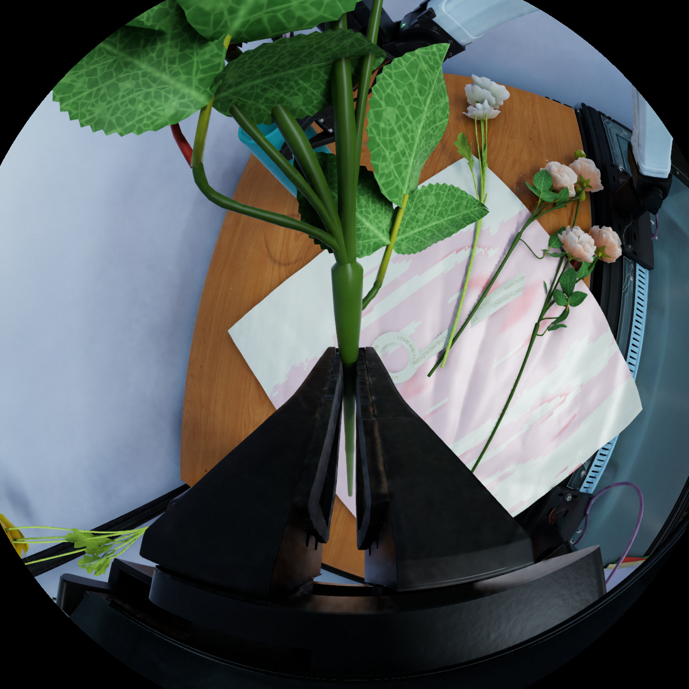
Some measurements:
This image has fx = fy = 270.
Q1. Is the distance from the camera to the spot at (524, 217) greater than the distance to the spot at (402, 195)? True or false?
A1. true

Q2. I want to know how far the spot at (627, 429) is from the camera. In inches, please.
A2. around 10.5 inches

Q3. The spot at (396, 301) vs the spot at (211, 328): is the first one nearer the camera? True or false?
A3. true

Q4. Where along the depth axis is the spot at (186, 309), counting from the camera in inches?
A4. around 19.5 inches

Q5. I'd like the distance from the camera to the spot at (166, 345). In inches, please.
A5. around 18.3 inches

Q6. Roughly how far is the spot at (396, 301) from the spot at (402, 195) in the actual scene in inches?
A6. around 13.2 inches

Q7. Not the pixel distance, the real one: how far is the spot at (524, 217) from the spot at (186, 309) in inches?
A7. around 25.8 inches

